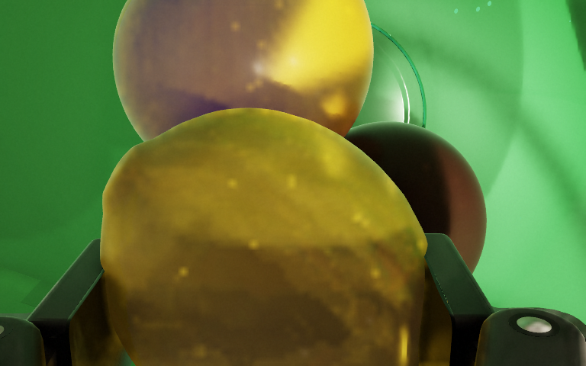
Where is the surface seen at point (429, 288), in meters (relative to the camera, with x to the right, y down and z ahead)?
(0.020, 0.016, 0.105)

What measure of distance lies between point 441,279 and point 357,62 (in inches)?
2.49

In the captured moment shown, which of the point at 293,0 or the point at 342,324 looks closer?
the point at 342,324

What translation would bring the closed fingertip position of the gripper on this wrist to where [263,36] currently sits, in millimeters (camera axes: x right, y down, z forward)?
(-2, -47, 6)

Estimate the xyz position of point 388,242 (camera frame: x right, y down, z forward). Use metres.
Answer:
(0.014, 0.009, 0.104)

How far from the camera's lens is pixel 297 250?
96mm

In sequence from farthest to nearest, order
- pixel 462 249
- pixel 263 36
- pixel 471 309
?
pixel 462 249
pixel 263 36
pixel 471 309

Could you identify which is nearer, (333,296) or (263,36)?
(333,296)

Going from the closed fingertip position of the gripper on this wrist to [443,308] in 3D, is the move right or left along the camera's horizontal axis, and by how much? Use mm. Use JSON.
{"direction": "right", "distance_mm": 24}

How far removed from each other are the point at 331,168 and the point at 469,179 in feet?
0.239

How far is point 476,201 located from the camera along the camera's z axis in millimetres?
166

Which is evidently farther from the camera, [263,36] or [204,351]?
[263,36]

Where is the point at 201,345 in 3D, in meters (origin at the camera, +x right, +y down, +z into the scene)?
(-0.013, 0.022, 0.097)

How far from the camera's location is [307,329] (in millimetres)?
96

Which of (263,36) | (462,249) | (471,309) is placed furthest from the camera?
(462,249)

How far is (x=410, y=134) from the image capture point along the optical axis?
0.553 feet

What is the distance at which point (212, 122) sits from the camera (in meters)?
0.109

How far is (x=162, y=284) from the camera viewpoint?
0.319 feet

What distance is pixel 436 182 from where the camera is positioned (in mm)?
160

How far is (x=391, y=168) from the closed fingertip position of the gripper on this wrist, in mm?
45

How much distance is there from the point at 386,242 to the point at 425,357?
0.70 inches

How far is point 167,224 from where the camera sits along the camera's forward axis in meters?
0.098

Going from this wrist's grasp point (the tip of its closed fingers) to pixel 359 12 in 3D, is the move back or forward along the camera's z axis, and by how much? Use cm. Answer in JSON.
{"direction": "forward", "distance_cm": 2.1}

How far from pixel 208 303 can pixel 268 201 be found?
0.016 m

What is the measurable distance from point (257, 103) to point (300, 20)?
0.018 meters

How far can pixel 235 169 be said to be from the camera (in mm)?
100

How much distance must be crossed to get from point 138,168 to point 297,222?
2.7 centimetres
